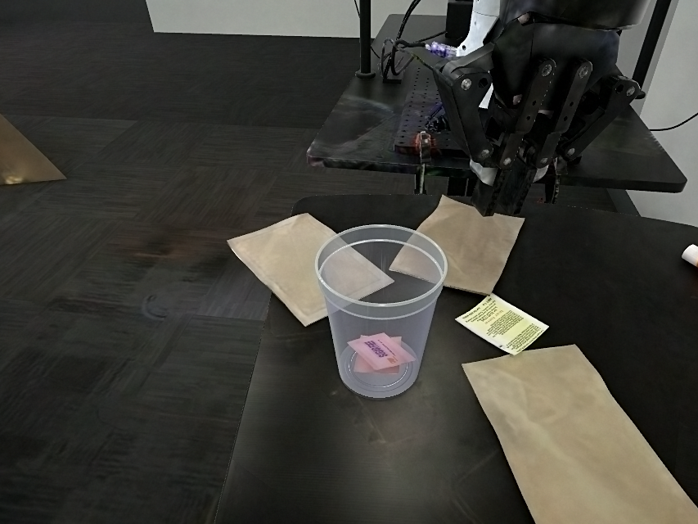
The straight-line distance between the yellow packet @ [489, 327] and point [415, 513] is 18.1 cm.
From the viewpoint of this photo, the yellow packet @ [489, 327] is 42.9 cm away.
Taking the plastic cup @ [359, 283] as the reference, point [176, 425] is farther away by 113.1 cm.
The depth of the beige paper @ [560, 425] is 35.0 cm.
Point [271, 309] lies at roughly 46.2 cm from the camera.
